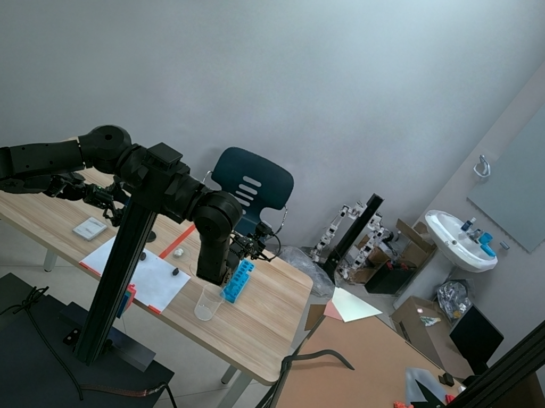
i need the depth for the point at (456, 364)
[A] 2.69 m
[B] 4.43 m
A
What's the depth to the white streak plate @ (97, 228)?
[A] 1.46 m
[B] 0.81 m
A
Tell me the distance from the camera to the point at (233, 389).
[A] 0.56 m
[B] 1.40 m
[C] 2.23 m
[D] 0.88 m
B
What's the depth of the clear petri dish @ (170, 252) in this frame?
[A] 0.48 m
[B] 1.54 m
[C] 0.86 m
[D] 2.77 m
B
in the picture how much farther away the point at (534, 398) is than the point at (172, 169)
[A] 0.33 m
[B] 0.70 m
B
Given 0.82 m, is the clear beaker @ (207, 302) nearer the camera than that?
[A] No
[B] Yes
A
